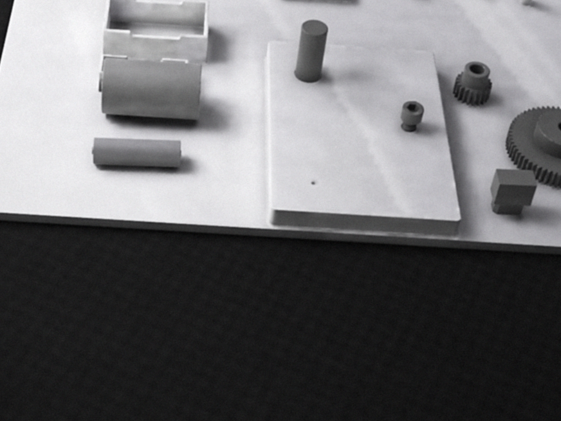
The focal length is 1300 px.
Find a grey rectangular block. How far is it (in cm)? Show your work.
Pixel: (508, 185)
Endpoints: (490, 191), (534, 193)
Apparent size = √((534 − 490)² + (193 − 191)²) = 44 px
Physical size ≈ 2.4 cm
Distance = focal length × physical size / apparent size = 1300 × 2.4 / 44 = 70.9 cm
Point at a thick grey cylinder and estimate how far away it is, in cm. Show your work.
Pixel: (156, 89)
Endpoints: (98, 85), (200, 91)
Apparent size = √((200 − 98)² + (91 − 85)²) = 102 px
Physical size ≈ 6.2 cm
Distance = focal length × physical size / apparent size = 1300 × 6.2 / 102 = 79.0 cm
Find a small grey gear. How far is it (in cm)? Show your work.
Pixel: (478, 86)
Endpoints: (468, 105), (479, 61)
Apparent size = √((479 − 468)² + (105 − 61)²) = 45 px
Physical size ≈ 2.8 cm
Distance = focal length × physical size / apparent size = 1300 × 2.8 / 45 = 80.9 cm
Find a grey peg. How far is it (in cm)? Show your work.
Pixel: (316, 46)
Endpoints: (306, 83), (315, 20)
Apparent size = √((315 − 306)² + (83 − 20)²) = 64 px
Physical size ≈ 4.0 cm
Distance = focal length × physical size / apparent size = 1300 × 4.0 / 64 = 81.2 cm
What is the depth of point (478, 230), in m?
0.73
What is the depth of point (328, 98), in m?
0.78
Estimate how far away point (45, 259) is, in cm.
70.1
